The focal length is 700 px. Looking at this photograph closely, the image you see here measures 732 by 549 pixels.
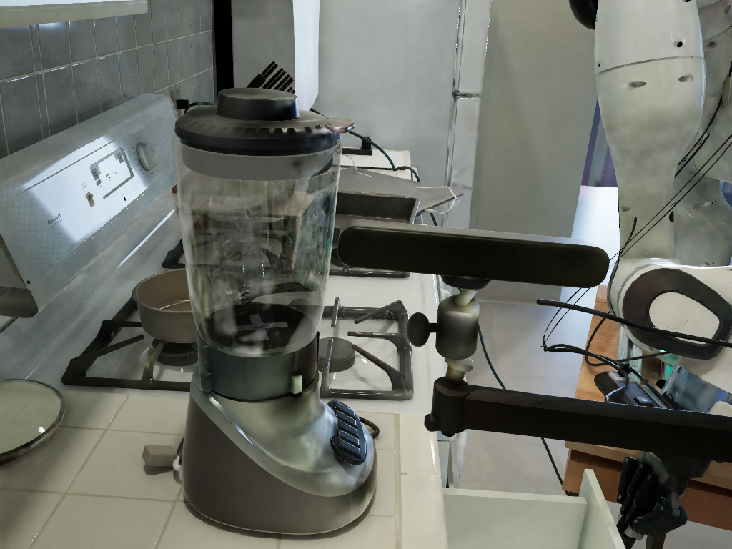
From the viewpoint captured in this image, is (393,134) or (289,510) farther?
(393,134)

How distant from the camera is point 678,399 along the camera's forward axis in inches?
30.28

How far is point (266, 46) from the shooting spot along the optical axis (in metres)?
2.18

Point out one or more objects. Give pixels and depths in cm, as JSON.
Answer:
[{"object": "blender", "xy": [259, 460], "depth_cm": 64.0}, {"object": "burner grate", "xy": [405, 369], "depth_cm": 98.4}]

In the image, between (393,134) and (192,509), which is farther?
(393,134)

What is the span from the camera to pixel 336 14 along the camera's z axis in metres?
2.14

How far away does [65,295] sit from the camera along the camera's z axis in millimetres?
1072

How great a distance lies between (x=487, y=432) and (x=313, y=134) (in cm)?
205.2

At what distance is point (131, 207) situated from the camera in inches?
46.21

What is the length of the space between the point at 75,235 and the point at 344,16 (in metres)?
1.41

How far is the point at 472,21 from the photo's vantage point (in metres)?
2.14

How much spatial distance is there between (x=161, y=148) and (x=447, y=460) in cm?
84.1

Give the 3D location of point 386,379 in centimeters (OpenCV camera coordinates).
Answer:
(2.9, 15.0, 101.2)

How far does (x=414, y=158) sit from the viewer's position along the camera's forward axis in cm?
229.7

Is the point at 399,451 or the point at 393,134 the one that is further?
the point at 393,134

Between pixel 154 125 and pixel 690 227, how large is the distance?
0.97m

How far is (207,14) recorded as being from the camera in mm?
2101

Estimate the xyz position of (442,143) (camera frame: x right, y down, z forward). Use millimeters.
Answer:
(246, -424, 2275)
